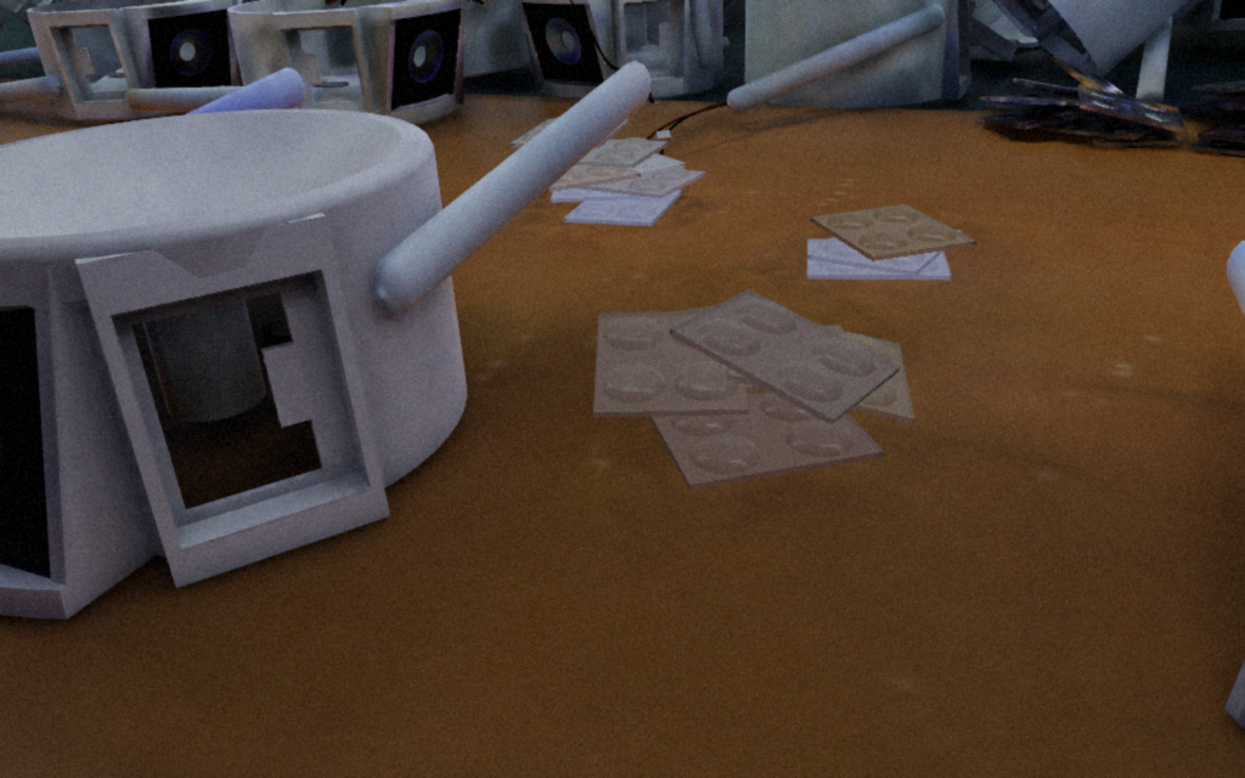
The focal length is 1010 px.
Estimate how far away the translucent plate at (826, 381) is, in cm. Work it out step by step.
Actual size ≈ 3.5 cm
Opposite edges: (704, 311), (866, 396)
Size in the image = √((866 − 704)² + (396 − 311)²) = 183 px
Distance from the camera = focal length × actual size / size in the image = 1010 × 3.5 / 183 = 19.3 cm
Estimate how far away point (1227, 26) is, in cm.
50.3
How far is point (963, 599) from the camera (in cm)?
14.1
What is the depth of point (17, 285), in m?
0.137
